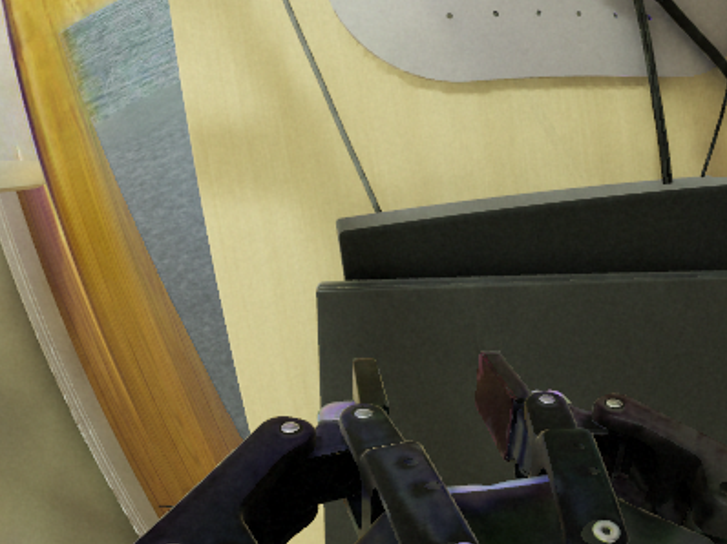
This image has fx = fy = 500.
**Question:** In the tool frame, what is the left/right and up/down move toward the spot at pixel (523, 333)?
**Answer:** 0.084 m to the right, 0.022 m down

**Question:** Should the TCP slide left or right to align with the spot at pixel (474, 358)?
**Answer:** right

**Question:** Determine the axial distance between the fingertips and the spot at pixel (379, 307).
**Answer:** 0.112 m

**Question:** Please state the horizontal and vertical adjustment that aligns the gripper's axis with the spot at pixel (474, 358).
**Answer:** 0.054 m to the right, 0.037 m down

